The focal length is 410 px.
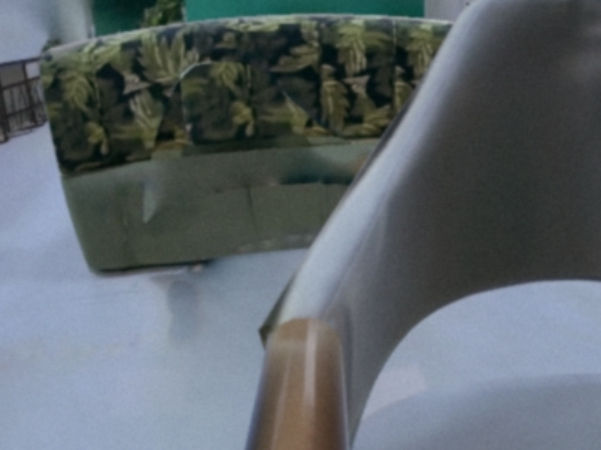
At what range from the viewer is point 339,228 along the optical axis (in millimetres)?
189

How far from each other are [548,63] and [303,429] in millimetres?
328

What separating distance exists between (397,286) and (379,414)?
156 mm

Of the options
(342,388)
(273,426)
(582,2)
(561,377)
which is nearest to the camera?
(273,426)

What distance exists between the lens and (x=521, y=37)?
0.270m

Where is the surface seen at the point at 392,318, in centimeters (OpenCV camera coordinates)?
(6.2, 6.1, 26.5)

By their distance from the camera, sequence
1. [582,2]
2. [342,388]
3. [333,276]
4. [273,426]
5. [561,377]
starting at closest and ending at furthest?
[273,426], [342,388], [333,276], [582,2], [561,377]

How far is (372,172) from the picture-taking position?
22.6cm

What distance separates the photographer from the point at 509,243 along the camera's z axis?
32.5 cm

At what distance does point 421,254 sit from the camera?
0.285 metres

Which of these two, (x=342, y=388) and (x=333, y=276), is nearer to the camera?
(x=342, y=388)

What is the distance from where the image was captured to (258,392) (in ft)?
0.381

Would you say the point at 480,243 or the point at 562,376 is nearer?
the point at 480,243

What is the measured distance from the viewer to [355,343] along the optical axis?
0.199m

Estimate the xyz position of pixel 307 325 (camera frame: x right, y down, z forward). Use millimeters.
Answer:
(3, 34, 137)

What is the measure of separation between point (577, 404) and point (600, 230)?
0.566 ft

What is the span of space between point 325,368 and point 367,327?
0.104 meters

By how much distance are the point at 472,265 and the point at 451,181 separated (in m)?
0.080

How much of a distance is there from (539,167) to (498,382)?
8.58 inches

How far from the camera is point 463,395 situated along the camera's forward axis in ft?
1.150

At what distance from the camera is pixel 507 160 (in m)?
0.300

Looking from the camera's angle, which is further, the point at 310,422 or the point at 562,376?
the point at 562,376

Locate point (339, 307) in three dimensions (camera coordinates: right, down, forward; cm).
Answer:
(1.6, 3.4, 16.7)
